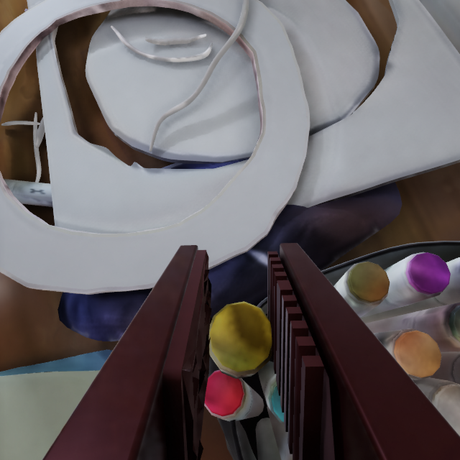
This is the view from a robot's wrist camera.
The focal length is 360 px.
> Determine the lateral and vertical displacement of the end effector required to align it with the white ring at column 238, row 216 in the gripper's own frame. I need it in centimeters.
It's 0.3 cm right and 1.3 cm down.
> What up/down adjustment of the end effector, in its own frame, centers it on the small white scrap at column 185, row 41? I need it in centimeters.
10.5 cm up in the wrist view.
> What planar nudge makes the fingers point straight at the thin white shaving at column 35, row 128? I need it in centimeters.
It needs 15.7 cm left and 4.0 cm up.
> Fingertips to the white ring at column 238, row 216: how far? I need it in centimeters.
It measures 13.7 cm.
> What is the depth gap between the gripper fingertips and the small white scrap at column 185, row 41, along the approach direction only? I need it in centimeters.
Looks like 23.4 cm.
